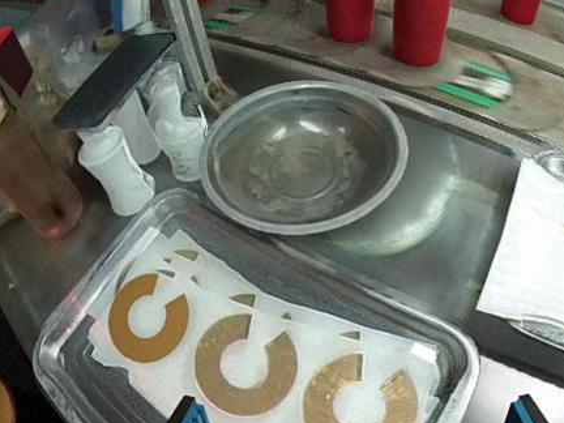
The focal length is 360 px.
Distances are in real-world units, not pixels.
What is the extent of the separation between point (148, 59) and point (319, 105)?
0.202m

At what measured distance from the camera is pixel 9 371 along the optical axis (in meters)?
0.451

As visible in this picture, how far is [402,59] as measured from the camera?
0.442 meters

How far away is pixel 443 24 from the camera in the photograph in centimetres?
38.5

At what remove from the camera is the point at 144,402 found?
0.883 feet

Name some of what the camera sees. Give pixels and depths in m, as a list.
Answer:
- metal bowl (285, 183): 0.373 m

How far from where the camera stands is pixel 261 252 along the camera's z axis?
12.61 inches

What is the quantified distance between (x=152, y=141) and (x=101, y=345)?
235 mm

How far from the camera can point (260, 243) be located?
31.7 cm

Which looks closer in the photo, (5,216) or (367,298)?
(367,298)

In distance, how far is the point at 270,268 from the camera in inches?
12.60

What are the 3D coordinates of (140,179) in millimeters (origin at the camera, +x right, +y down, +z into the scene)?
(-157, -32, 380)

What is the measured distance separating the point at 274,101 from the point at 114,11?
0.331 meters

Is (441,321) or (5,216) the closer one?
(441,321)

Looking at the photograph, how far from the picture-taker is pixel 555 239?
0.798 ft

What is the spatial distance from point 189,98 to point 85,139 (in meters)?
0.113

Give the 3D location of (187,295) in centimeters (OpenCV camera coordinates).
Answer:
(-8.7, 7.6, 31.9)

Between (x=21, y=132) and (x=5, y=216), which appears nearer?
(x=21, y=132)
